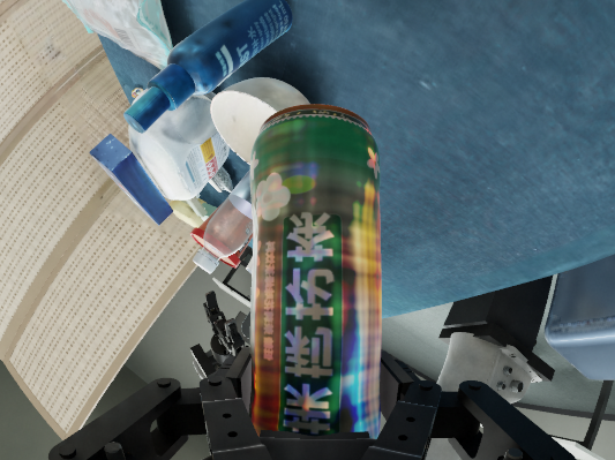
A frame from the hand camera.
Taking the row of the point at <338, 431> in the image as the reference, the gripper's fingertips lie above it.
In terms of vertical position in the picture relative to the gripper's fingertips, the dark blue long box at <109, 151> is further up.
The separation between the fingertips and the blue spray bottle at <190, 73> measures 18 cm.
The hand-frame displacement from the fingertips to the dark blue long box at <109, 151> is 23 cm left, 16 cm up and 15 cm forward.
